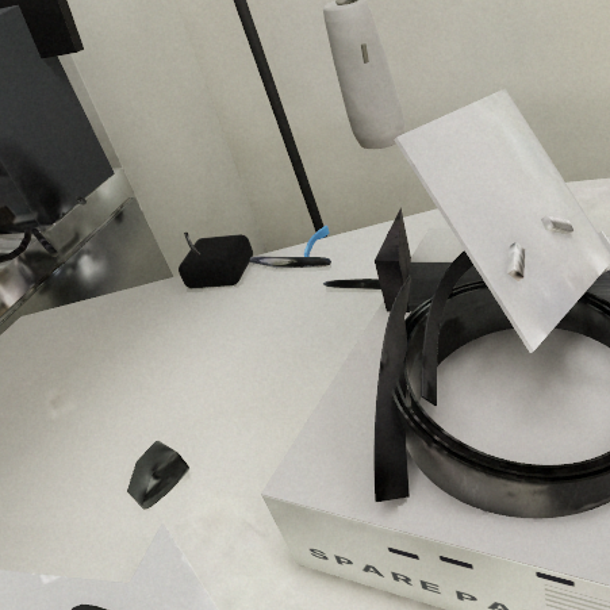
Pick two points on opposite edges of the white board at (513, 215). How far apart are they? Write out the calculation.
Actual size ≈ 20.3 cm
Opposite edges: (449, 113), (572, 307)
Size in the image = √((572 - 449)² + (307 - 113)²) = 230 px
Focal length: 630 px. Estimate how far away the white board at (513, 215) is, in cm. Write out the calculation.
Distance = focal length · actual size / size in the image = 630 · 20.3 / 230 = 55.6 cm
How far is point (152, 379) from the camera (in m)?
0.857
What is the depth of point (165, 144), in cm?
173.9
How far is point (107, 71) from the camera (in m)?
1.528
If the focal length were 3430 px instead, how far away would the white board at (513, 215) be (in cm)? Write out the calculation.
Distance = focal length · actual size / size in the image = 3430 · 20.3 / 230 = 302.7 cm
